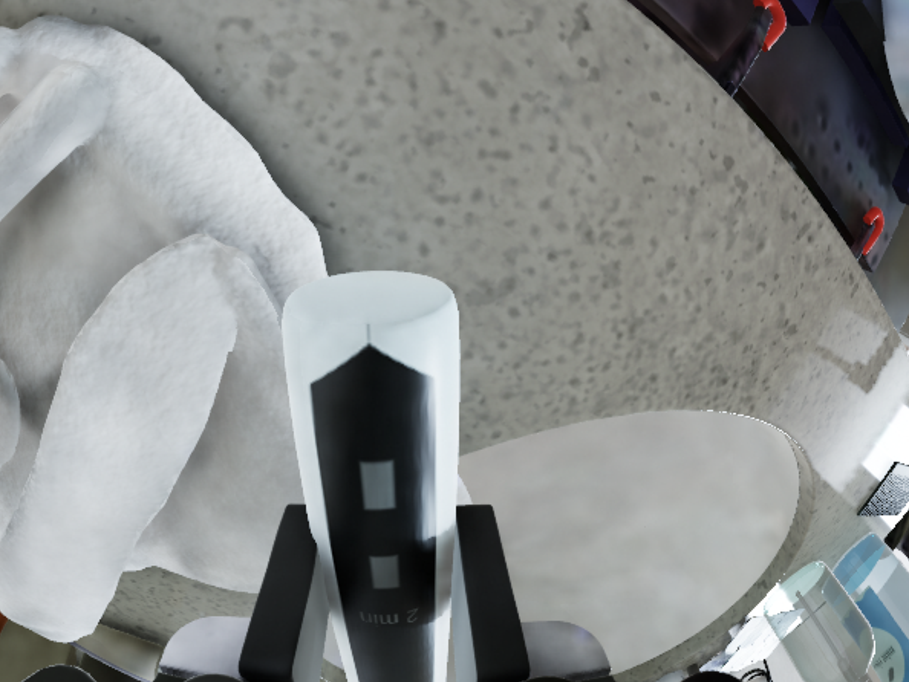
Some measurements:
Compute the depth of the clear bottle at <813, 600> in camera coordinates. Give it in millimeters. Reply in plain English.
=> The z-distance from the camera to the clear bottle at <813, 600> is 247 millimeters.
Relative to the gripper, is the clear bottle at <813, 600> on the left? Reply YES or NO.
=> NO
To aim straight at the clear bottle at <813, 600>, how far up or down in the end effector's frame should the gripper travel, in millimeters? Reply in plain English.
=> According to the wrist camera, the clear bottle at <813, 600> sits relative to the claw's center line at 251 millimeters down.
